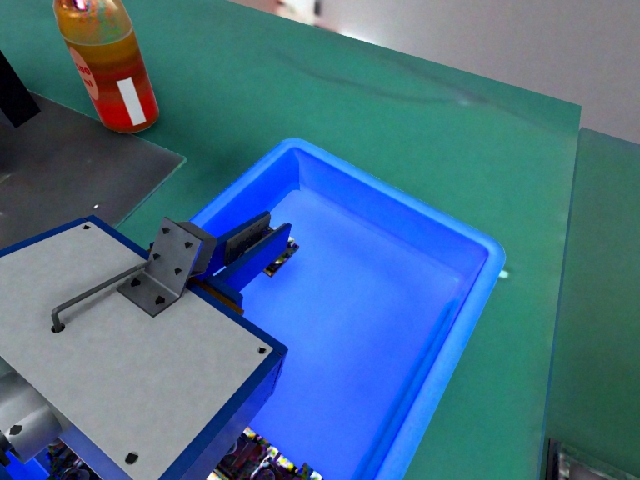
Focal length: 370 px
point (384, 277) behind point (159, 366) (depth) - 8 inches
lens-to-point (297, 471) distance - 11 inches
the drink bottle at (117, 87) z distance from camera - 17 inches
